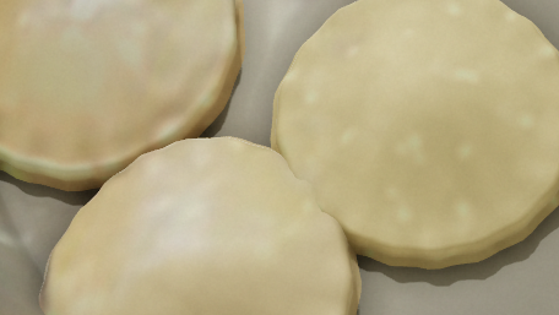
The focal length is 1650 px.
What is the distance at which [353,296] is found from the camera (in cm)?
26.3

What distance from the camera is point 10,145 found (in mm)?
276

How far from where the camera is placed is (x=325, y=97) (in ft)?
0.89

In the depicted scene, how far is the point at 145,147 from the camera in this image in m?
0.27

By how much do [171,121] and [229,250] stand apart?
0.03 m

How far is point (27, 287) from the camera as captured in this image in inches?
10.52

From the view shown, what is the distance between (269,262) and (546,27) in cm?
6.3

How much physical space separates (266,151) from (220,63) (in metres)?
0.02

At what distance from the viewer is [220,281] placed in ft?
0.84

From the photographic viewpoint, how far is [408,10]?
0.28m

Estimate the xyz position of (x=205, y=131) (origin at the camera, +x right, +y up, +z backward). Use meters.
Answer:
(-0.012, 0.004, -0.278)

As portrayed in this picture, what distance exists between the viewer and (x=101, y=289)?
262mm

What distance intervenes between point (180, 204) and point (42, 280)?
0.03 m

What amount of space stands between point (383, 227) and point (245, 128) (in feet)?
0.10

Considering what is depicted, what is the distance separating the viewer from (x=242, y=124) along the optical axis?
277 mm

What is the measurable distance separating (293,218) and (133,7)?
1.81 inches

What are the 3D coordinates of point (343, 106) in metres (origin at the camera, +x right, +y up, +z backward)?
(0.010, 0.008, -0.268)

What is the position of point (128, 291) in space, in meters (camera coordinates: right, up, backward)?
(-0.024, -0.021, -0.259)
